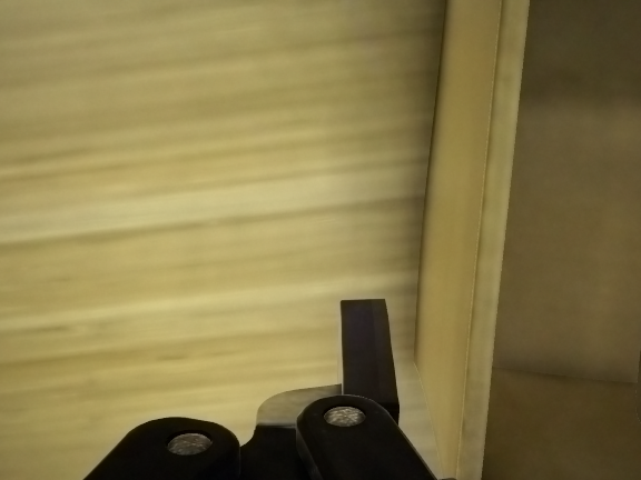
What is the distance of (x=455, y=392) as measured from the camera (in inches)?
11.22

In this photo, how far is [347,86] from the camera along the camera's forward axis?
352 millimetres

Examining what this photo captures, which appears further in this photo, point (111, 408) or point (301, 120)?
point (111, 408)

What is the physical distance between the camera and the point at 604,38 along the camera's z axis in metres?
0.339

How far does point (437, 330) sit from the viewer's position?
325 mm

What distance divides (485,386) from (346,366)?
134 millimetres

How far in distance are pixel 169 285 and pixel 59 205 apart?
0.049 metres

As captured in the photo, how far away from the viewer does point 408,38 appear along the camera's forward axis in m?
0.346

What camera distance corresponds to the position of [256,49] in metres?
0.349

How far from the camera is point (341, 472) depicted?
0.360 feet

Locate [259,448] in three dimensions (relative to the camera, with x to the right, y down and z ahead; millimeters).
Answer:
(-8, 26, 126)

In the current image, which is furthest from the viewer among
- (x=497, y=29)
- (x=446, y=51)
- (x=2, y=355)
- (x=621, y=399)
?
(x=2, y=355)

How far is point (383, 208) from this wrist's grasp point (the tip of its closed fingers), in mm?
199

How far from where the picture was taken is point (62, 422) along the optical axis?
0.400 metres

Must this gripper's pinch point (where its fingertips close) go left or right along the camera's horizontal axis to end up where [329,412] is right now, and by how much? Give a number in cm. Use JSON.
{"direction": "left", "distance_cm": 3.1}

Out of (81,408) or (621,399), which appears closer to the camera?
(621,399)

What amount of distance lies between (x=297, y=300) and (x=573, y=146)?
0.116m

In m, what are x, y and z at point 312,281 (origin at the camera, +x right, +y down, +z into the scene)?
(-0.003, 0.016, 0.377)

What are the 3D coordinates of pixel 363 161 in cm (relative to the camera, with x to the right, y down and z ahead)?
(1.5, -2.8, 36.1)

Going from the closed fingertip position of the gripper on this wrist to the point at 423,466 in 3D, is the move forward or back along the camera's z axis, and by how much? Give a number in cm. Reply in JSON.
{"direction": "back", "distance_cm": 5.9}

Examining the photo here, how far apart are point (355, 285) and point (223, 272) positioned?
4.9 cm

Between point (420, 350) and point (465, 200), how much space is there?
0.340 feet

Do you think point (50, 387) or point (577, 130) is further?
point (50, 387)

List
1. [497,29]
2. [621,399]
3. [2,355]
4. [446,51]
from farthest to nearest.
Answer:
[2,355] → [621,399] → [446,51] → [497,29]

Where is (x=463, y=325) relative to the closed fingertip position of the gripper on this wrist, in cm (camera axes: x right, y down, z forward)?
(0.7, 0.5, 10.5)

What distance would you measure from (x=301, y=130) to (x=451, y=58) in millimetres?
62

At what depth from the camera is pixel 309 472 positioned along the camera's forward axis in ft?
0.382
